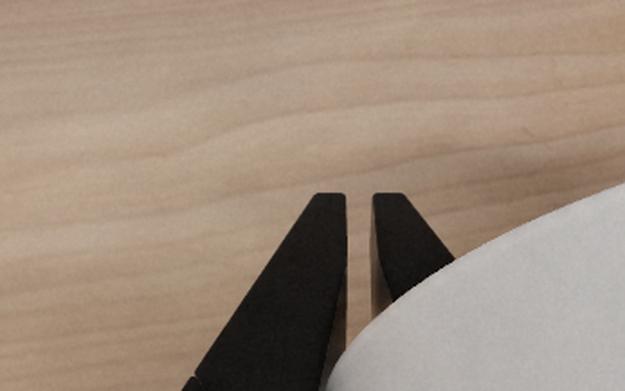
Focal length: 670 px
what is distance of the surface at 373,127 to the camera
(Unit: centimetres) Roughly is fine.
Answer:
Roughly 18 cm from the viewpoint.
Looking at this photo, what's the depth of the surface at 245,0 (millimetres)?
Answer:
That's 187 mm.
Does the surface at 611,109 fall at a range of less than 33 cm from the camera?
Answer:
yes
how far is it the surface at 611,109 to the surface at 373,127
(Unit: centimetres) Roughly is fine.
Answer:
6 cm
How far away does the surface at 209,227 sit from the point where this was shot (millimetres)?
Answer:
The camera is 172 mm from the surface at 209,227.
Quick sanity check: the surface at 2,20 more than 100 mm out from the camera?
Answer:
yes
